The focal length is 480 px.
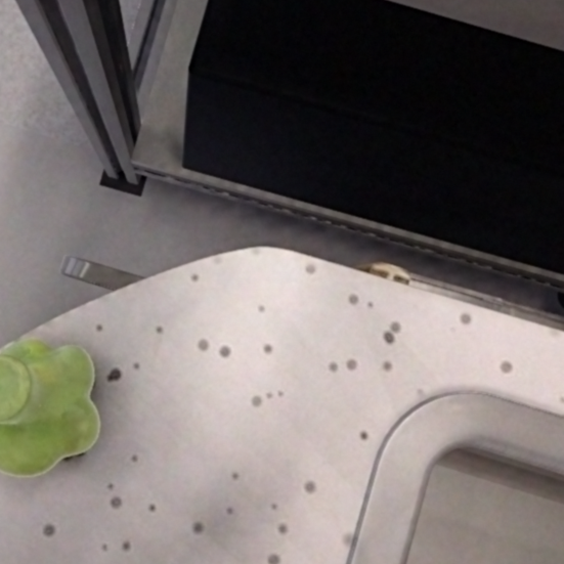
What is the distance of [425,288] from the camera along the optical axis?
302 millimetres

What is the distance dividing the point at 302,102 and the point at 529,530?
0.236m

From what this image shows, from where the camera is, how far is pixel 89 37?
24.1cm

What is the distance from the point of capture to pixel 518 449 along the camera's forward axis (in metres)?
0.156

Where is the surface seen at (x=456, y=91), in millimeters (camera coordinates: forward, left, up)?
(310, -94, 114)

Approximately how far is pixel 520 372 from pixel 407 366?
0.033 m

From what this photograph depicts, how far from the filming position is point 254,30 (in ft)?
0.924

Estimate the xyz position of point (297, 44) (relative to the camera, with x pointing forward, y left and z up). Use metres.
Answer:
(0.288, -0.003, 0.142)

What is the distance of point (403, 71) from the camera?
303mm

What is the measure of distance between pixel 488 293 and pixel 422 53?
1.780ft

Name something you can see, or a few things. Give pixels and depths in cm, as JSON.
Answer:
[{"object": "green broccoli", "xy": [12, 387], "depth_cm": 8.7}]

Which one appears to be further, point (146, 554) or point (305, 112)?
point (305, 112)

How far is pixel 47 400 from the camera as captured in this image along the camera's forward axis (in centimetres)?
10.1

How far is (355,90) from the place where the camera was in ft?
0.968

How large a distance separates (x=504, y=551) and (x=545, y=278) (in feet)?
1.353

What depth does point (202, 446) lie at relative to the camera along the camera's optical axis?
5.39 inches

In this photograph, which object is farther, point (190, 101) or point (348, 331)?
point (190, 101)
